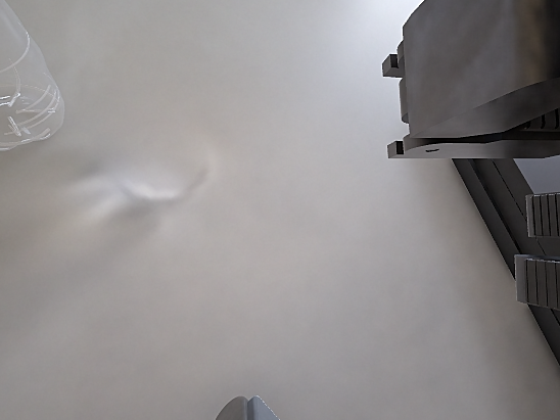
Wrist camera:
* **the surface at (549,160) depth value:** 23 centimetres.
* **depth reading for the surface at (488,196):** 24 centimetres.
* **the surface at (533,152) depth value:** 6 centimetres.
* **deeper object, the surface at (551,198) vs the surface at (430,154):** The surface at (551,198).
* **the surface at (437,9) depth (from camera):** 4 centimetres.
